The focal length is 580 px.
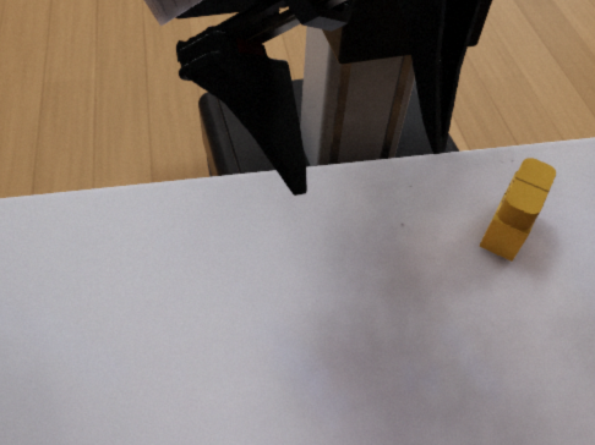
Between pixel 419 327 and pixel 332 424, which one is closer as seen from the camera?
pixel 332 424

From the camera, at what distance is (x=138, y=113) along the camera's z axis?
165.0 cm

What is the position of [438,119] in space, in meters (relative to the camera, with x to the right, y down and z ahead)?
(0.060, -0.043, 0.243)

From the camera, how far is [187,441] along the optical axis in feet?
1.21

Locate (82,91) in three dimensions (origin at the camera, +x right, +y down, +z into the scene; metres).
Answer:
(-0.619, -0.378, 1.696)

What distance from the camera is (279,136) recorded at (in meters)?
0.30

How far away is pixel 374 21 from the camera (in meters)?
0.78

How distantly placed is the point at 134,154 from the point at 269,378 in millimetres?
1258

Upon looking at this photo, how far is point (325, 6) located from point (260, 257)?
23.4 cm

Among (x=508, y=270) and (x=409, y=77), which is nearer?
(x=508, y=270)

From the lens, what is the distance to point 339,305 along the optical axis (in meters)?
0.44

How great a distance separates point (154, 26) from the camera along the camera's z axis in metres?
1.90

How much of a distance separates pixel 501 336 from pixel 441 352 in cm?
5.0

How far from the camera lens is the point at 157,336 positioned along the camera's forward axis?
1.361ft

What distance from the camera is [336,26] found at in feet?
0.92

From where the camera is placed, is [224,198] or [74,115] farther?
[74,115]

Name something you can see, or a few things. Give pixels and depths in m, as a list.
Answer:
- yellow block (516, 209): 0.430 m

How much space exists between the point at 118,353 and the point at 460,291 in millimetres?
262
